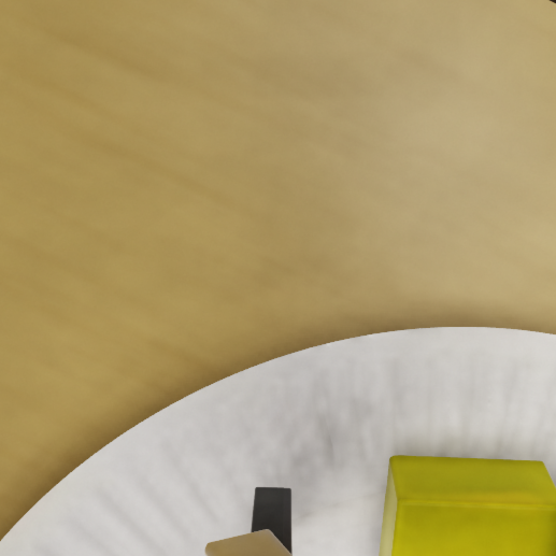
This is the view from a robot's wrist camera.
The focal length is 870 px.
the spot at pixel (266, 308) camera depth (cm): 18.6
the yellow block seen at (470, 541) camera depth (cm): 15.8
the spot at pixel (413, 145) camera depth (cm): 18.8
the spot at pixel (27, 115) camera depth (cm): 18.9
